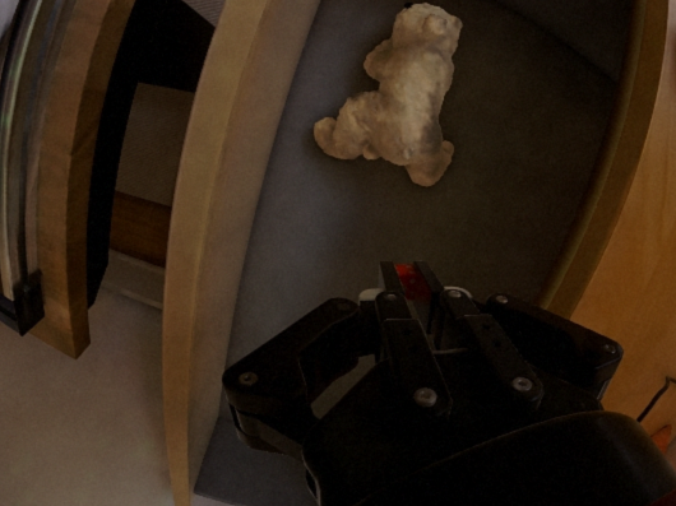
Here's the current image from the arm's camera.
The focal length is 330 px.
What's the range from the camera to the spot at (401, 249) (mm)?
395
Camera distance of the white plush animal at (404, 57) (mm)?
254
How far from the camera would you say the spot at (459, 383) is (mm)?
82
The spot at (593, 440) is how far from the camera (mm)?
31
Tell which is farther away: the spot at (33, 52) or the spot at (396, 493).
spot at (33, 52)
